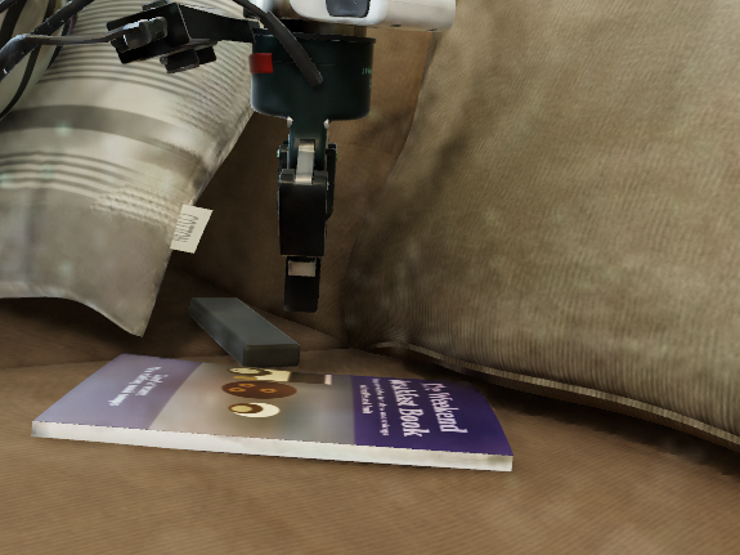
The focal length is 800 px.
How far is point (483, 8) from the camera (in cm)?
61.8
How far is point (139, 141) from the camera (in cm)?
60.5
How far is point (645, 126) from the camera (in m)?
0.44
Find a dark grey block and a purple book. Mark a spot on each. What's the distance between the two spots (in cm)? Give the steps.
Dark grey block: at (218, 318), depth ≈ 61.3 cm
Purple book: at (292, 413), depth ≈ 41.8 cm
Difference across the image ≈ 9.8 cm
Depth difference = 61.3 - 41.8 = 19.5 cm
Distance = √(difference across the image² + depth difference²) = √(9.8² + 19.5²) = 21.8 cm
